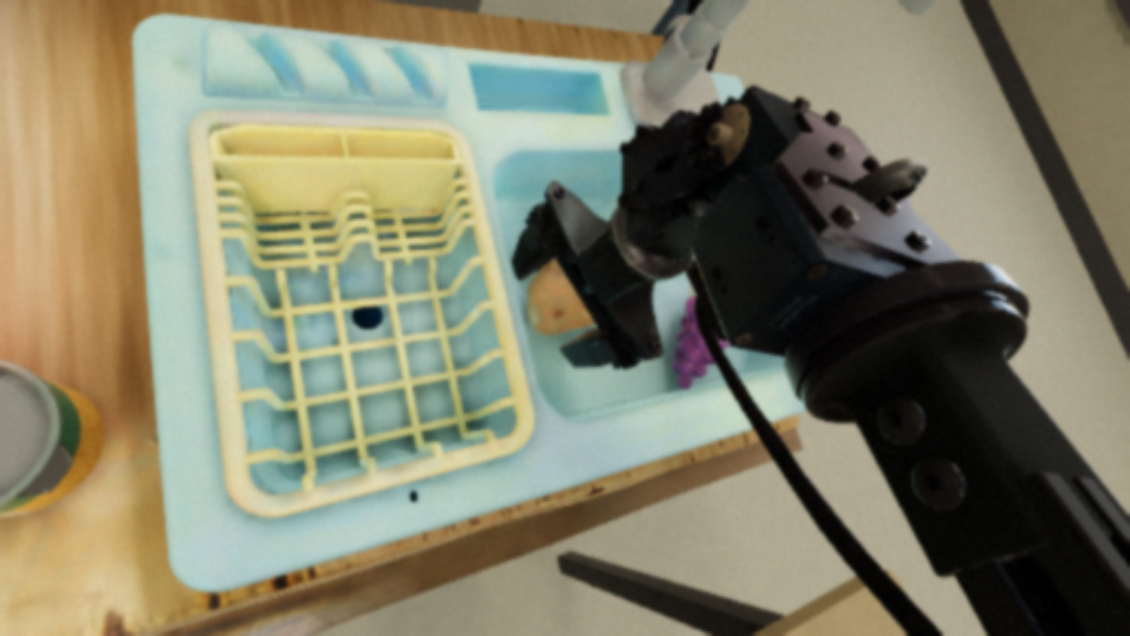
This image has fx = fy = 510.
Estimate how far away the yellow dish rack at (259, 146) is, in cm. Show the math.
Actual span: about 18.1 cm
Opposite edges: (342, 115), (383, 489)
Span in pixels = sqrt((383 - 342)^2 + (489 - 115)^2) = 376 px
Distance = focal length * actual span / span in pixels = 510 * 18.1 / 376 = 24.6 cm
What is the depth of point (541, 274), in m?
0.318
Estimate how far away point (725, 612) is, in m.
0.610
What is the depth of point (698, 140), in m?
0.159
